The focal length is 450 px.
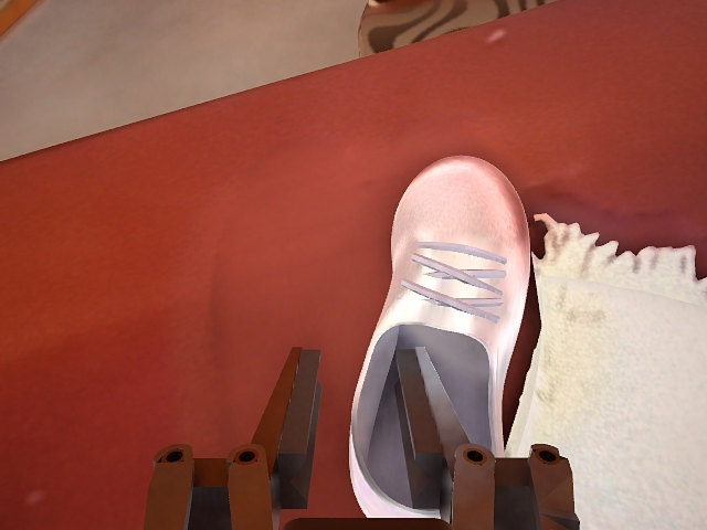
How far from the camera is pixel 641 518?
6.43 inches

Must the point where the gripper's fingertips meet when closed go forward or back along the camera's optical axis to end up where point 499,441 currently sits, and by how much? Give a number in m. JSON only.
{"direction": "back", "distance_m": 0.027}

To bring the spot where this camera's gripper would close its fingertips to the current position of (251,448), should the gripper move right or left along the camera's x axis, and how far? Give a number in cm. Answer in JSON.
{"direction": "left", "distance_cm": 2.8}

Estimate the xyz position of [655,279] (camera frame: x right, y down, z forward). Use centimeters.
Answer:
(14.1, 0.7, 20.8)

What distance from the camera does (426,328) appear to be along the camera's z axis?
20.3cm

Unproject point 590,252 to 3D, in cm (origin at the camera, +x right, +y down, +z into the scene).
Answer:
(11.5, -0.6, 21.7)

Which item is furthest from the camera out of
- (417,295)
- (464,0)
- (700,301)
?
(464,0)

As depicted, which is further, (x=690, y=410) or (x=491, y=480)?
(x=690, y=410)

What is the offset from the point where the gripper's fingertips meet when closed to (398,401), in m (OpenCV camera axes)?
(0.016, 0.010, -0.010)

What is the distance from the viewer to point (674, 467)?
167mm

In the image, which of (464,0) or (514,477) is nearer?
(514,477)

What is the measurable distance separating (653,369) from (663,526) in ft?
0.19

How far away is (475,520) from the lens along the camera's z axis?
0.09 meters

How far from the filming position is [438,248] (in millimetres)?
188

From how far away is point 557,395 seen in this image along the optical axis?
0.614ft

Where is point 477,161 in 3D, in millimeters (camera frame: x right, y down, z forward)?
(63, -53, 227)

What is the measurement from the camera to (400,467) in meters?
0.18

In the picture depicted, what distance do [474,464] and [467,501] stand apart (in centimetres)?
1.3

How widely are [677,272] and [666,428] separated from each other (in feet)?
0.25

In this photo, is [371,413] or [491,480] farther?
[371,413]

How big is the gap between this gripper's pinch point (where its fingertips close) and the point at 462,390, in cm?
4.7

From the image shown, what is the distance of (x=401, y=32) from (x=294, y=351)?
0.68 metres

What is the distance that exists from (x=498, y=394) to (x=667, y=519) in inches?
2.91

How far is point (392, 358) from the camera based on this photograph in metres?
0.20

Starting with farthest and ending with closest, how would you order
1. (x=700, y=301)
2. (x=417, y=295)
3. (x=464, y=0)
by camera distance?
(x=464, y=0) > (x=700, y=301) > (x=417, y=295)

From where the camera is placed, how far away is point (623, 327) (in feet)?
0.64

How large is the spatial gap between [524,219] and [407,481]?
128 millimetres
